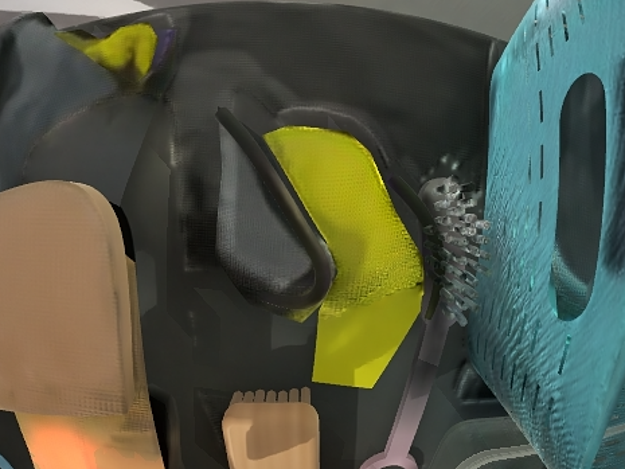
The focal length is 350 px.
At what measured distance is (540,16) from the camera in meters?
0.08

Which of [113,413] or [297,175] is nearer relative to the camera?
[113,413]

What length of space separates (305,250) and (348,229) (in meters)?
0.02

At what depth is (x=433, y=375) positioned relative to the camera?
133 mm

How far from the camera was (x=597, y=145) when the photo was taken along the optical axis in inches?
4.49

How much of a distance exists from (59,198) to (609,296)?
0.414 ft

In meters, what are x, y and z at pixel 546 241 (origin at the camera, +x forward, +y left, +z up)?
(0.082, -0.064, 0.000)

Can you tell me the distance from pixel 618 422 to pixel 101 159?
251mm

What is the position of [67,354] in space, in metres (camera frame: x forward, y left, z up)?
(0.073, 0.065, -0.031)

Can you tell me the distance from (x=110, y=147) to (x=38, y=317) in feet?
0.24

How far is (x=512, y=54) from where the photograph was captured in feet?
0.33

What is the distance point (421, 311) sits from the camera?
0.13m

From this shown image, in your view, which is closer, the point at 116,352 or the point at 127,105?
the point at 116,352

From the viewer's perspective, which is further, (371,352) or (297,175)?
(371,352)

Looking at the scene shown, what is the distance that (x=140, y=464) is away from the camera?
0.09 meters

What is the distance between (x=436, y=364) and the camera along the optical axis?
0.433ft

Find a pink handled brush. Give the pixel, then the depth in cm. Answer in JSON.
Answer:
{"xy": [444, 207], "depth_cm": 11.5}

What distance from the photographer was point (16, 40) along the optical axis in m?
0.10
